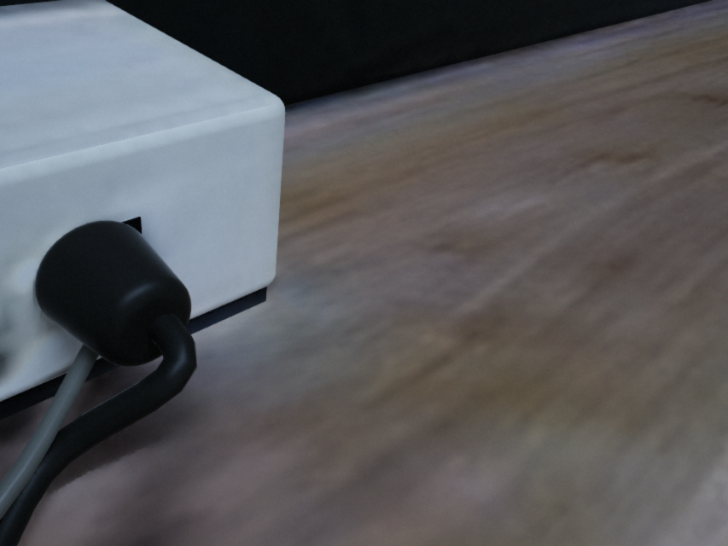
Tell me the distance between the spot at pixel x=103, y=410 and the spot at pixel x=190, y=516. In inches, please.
0.9 in
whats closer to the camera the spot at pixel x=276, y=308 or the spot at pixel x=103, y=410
the spot at pixel x=103, y=410
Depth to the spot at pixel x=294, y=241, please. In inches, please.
7.4 in
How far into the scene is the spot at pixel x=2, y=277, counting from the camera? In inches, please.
4.6 in
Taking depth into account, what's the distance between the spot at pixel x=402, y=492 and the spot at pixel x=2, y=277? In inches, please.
2.9 in
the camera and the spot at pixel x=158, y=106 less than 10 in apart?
yes
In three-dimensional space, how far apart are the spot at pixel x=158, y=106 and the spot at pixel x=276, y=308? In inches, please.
2.1 in
